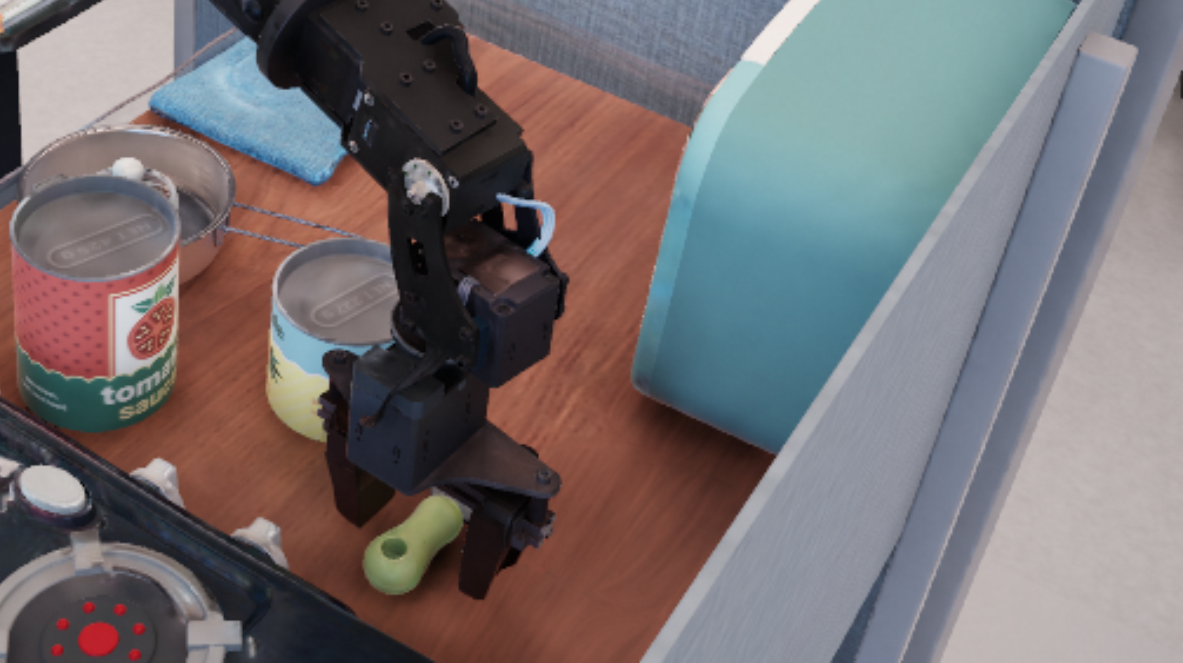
Check the length of the tomato sauce can at [111, 309]. Report lengths in inches. Answer: 4 in.
What's the z-distance of the tomato sauce can at [111, 309] from the camera in inches? Answer: 26 in.
Is the tomato sauce can at [111, 309]'s width under 1.9 in? Answer: No.
